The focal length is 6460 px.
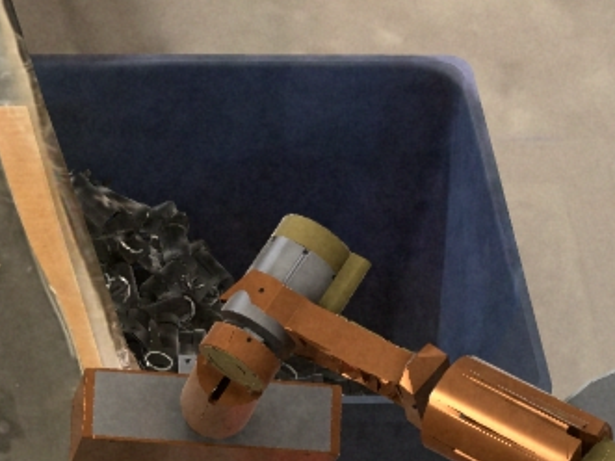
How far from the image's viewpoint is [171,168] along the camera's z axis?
5.170m

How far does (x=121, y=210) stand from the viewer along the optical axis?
5126mm

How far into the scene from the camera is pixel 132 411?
152.44 inches

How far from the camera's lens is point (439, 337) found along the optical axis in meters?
5.164

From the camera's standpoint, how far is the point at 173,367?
5.020 m

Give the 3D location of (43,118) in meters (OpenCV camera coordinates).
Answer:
(-0.180, -0.077, 4.404)

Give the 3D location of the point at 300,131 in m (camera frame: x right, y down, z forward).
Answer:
(-0.006, -0.080, 5.168)

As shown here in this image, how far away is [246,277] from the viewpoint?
3.750m

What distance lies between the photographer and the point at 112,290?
5.057m

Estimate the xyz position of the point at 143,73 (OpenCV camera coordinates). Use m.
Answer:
(-0.129, -0.124, 5.105)

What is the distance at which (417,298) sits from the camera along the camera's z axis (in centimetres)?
523.2

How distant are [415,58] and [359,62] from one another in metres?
0.046

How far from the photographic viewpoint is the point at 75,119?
16.808ft
